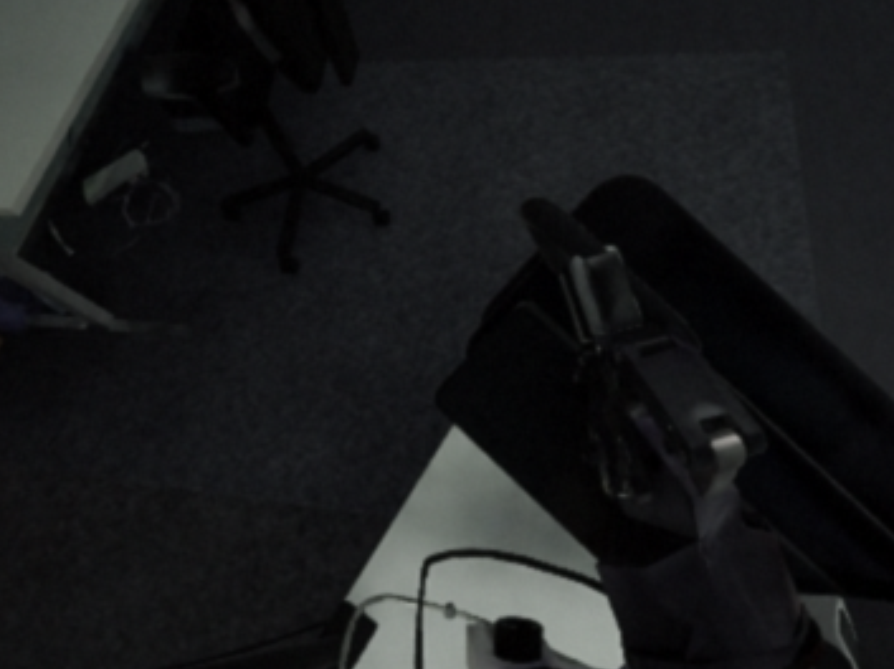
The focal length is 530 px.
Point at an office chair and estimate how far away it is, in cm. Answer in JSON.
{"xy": [249, 16], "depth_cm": 98.4}
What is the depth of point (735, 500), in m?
0.187
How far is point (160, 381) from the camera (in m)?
1.675
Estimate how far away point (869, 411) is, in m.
0.361
